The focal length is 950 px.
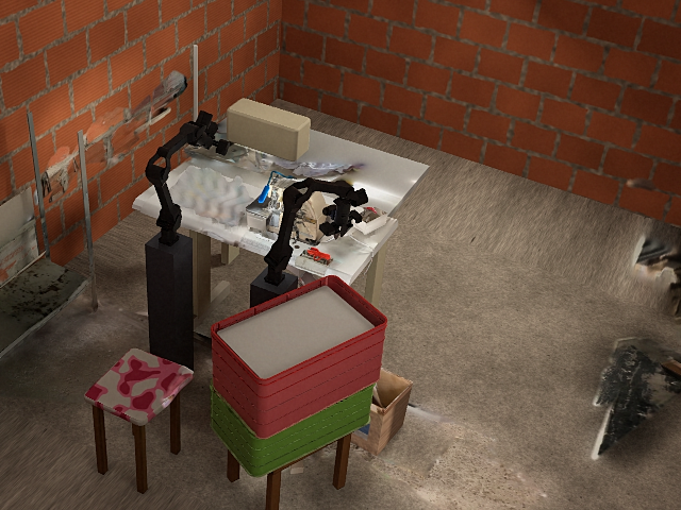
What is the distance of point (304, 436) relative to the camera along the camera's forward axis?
358.4 centimetres

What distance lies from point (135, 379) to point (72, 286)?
100.8 centimetres

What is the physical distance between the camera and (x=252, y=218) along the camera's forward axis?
13.107ft

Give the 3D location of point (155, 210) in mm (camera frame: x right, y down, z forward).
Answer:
(-801, -192, 4114)

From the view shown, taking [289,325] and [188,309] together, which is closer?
[289,325]

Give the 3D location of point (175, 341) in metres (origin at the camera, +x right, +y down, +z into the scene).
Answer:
(-0.721, 0.378, 4.132)

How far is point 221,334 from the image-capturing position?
11.295ft

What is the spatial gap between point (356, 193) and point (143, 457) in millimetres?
1338

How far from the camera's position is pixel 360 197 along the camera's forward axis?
3.79 meters

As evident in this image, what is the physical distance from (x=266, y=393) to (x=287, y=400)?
123 millimetres

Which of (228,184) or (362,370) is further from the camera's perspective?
(228,184)

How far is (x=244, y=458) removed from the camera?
3548 millimetres

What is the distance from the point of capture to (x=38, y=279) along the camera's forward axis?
14.896 ft

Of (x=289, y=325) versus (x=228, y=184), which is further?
(x=228, y=184)

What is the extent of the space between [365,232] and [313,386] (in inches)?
35.12

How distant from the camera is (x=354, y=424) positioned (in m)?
3.75

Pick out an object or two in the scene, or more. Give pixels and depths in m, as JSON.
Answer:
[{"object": "green plastic crate", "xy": [256, 456], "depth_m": 3.477}, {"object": "red plastic crate", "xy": [253, 366], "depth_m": 3.319}, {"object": "crumpled fabric", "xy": [234, 199], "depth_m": 4.177}]

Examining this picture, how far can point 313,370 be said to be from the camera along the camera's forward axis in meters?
3.37
